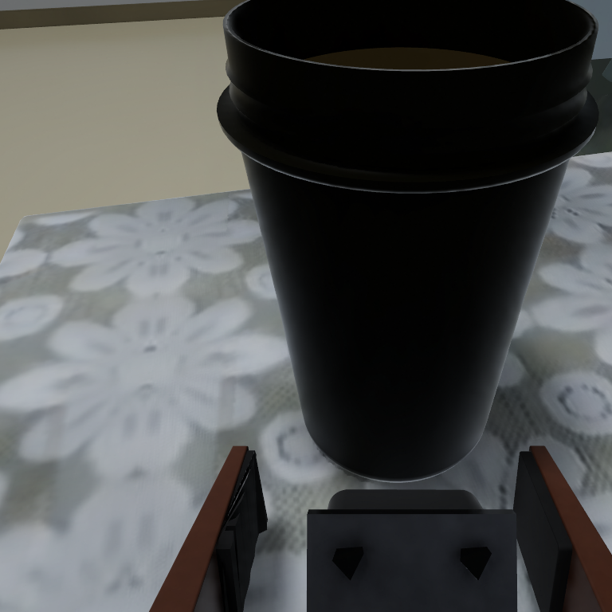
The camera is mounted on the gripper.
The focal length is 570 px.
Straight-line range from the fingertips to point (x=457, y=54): 126 mm.
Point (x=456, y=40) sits 129 mm from the gripper's fingertips.
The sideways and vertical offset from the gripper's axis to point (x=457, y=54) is 20 mm to the right and 114 mm up.
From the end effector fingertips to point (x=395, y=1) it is 137 mm.
